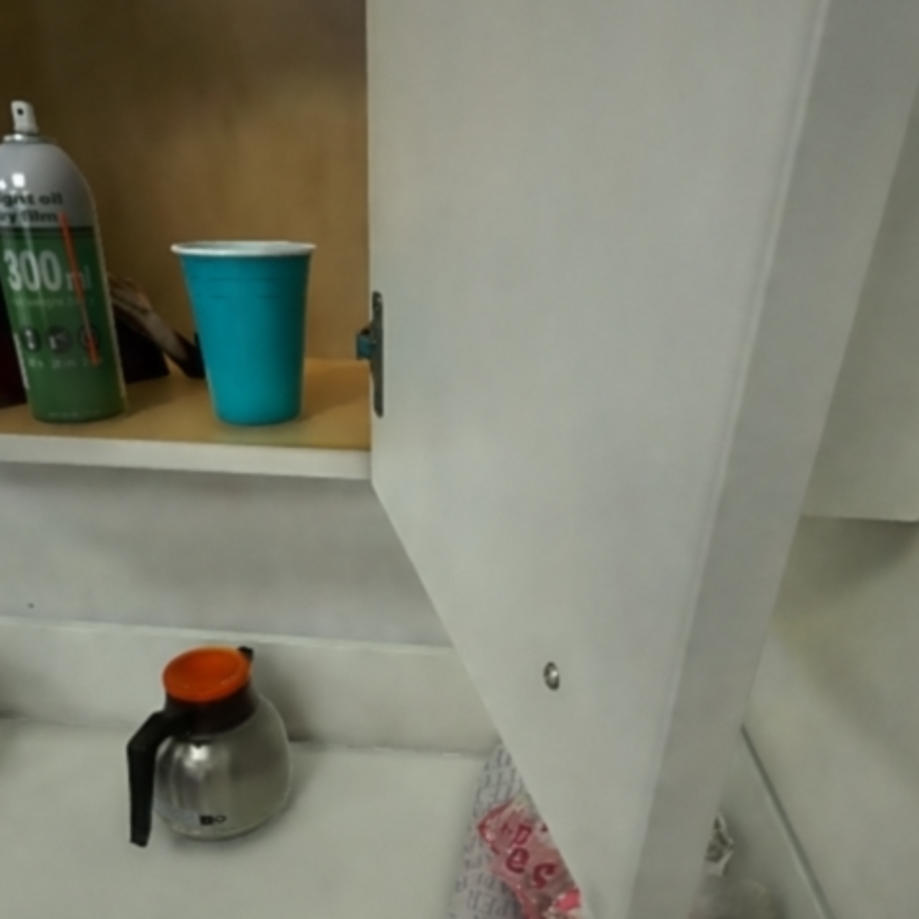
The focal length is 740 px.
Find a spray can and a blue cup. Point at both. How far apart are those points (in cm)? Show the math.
Spray can: pixel (16, 187), depth ≈ 45.0 cm
Blue cup: pixel (230, 285), depth ≈ 46.7 cm
Difference in the image plane ≈ 13.7 cm
Depth difference = 46.7 - 45.0 = 1.7 cm
Distance = √(difference in the image plane² + depth difference²) = √(13.7² + 1.7²) = 13.8 cm
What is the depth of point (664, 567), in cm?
14.6
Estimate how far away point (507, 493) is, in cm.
23.1
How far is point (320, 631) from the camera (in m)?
0.907
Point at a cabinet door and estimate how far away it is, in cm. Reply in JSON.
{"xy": [659, 16], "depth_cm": 13.2}
